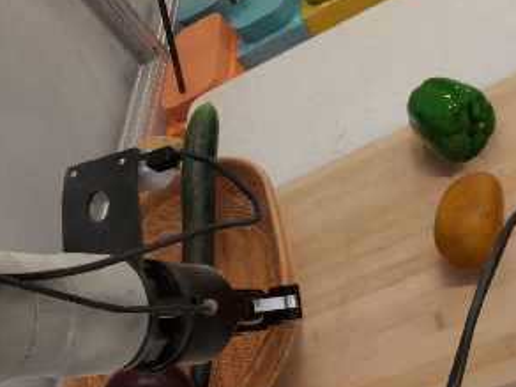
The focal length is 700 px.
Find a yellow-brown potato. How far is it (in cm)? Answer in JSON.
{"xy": [460, 246], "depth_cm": 60.9}
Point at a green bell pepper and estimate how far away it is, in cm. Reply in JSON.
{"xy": [453, 106], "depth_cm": 68.4}
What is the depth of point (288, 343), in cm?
64.3
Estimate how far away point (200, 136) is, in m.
0.790
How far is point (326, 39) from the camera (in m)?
1.054
